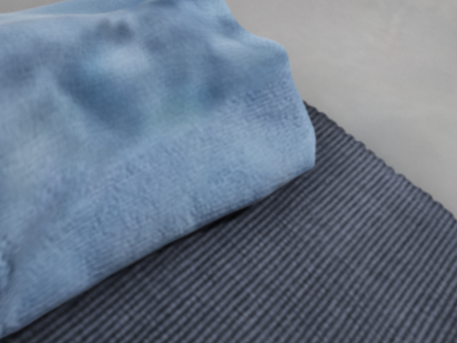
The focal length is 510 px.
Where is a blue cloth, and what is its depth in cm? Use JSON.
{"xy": [8, 135], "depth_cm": 13.5}
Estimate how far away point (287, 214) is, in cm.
21.3
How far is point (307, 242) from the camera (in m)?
0.206
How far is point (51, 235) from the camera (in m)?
0.149
